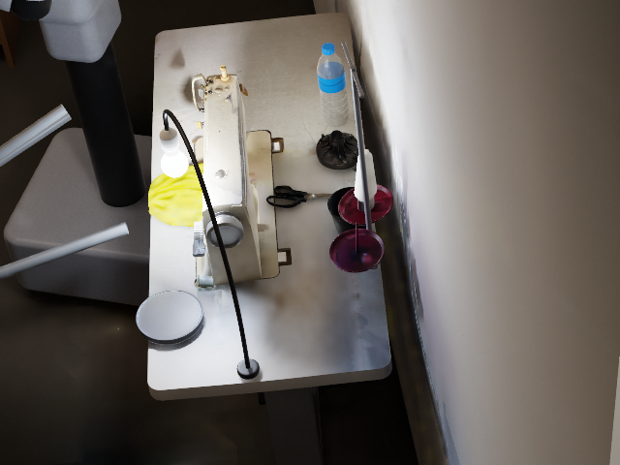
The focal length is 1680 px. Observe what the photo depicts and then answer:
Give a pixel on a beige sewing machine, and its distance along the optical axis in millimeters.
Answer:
(242, 195), 3564 millimeters

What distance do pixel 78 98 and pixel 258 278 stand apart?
949 mm

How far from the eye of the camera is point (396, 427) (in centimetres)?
434.3

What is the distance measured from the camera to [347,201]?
12.032 ft

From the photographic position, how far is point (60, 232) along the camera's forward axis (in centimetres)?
458.9

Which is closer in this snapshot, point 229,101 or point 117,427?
point 229,101

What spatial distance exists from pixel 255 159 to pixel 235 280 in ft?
1.297

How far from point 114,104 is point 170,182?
21.28 inches

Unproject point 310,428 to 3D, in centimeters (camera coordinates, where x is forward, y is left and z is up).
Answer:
(370.0, -0.1, -43.3)

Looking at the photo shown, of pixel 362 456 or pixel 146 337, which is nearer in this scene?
pixel 146 337

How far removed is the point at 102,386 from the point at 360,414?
71.4cm

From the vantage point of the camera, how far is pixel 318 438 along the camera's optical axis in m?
3.761

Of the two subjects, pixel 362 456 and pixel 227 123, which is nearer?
pixel 227 123

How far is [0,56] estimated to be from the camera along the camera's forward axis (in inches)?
219.63

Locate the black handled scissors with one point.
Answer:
(298, 197)

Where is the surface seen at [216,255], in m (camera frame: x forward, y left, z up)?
(3.633, 0.202, -0.049)

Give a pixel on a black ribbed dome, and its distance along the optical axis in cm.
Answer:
[331, 144], 390.4 cm

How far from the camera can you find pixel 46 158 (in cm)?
480.5

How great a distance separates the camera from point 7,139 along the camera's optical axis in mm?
5284

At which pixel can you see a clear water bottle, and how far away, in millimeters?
[332,77], 3898 millimeters

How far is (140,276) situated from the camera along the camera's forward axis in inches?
178.77
